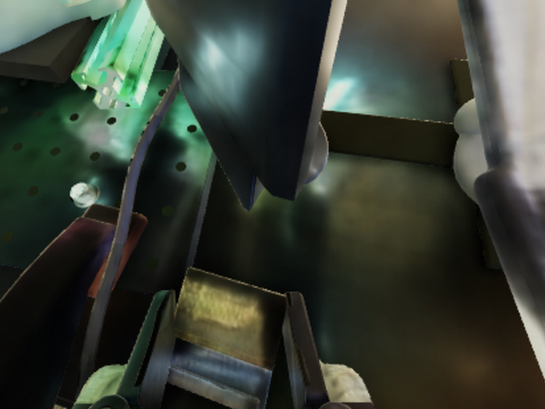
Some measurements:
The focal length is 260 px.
- Measure the gap from the fingertips to the cord near x=139, y=156. Use inches.
- about 2.8 inches
